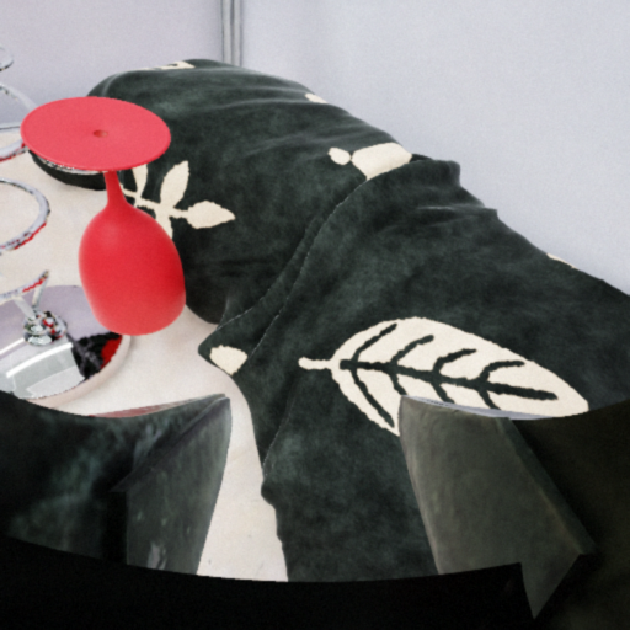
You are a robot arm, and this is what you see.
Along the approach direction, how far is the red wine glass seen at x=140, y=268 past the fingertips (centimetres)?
About 16.7 cm
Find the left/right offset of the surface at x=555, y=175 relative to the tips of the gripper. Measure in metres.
Right: 0.232 m
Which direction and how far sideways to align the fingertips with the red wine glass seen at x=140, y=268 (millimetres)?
Left: 132 mm
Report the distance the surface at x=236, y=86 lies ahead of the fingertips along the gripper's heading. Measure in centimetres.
About 37.7 cm
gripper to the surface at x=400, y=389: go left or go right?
Right
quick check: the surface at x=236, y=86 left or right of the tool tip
Left
